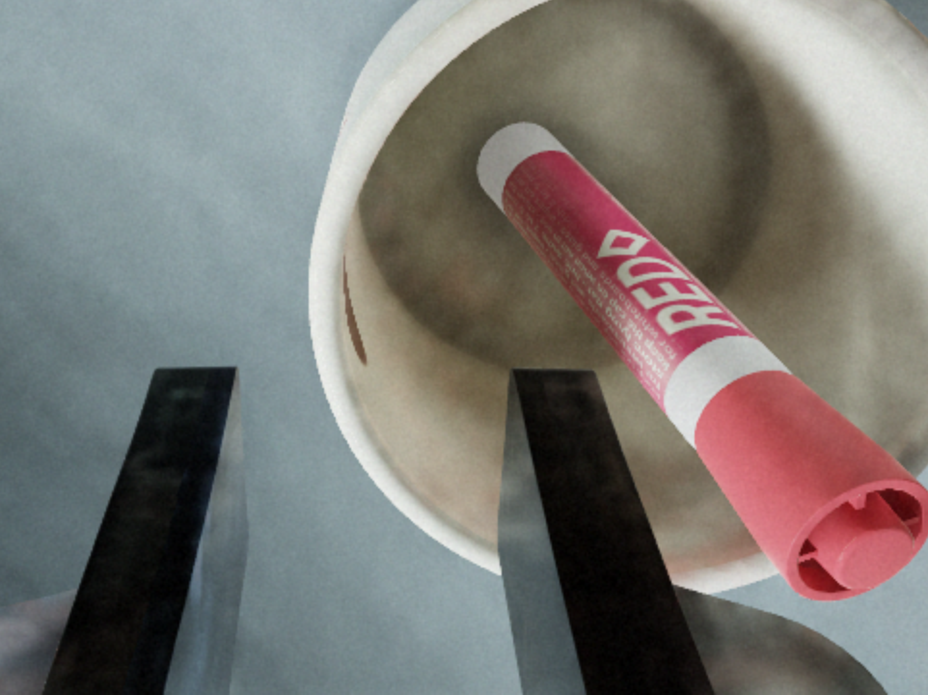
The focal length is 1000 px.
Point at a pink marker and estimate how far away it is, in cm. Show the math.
Position in the image: (643, 292)
Edges: (579, 306), (657, 241)
Size in the image = sqrt((657 - 579)**2 + (306 - 241)**2) = 102 px
True size ~ 1.7 cm
Depth = focal length * true size / size in the image = 1000 * 1.7 / 102 = 16.7 cm
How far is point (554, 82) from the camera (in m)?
0.216
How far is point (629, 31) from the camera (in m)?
0.213
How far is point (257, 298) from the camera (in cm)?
23.6
